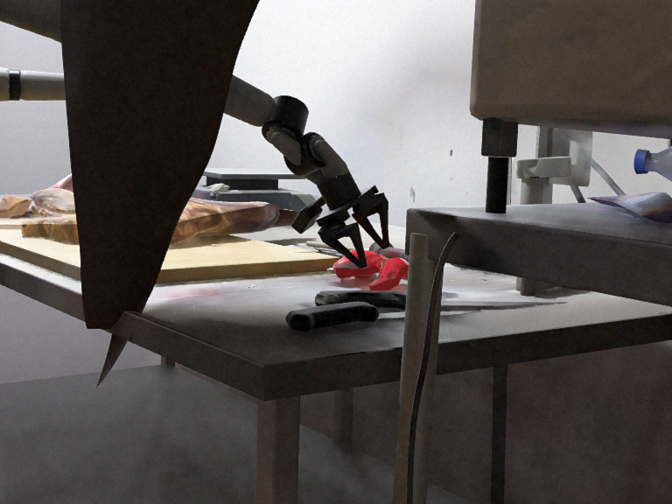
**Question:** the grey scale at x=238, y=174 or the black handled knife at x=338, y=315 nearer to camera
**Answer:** That would be the black handled knife.

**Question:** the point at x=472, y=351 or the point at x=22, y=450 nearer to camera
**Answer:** That would be the point at x=472, y=351.

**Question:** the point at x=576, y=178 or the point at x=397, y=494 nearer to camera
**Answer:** That would be the point at x=397, y=494.

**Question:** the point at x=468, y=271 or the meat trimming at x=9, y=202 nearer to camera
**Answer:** That would be the point at x=468, y=271.

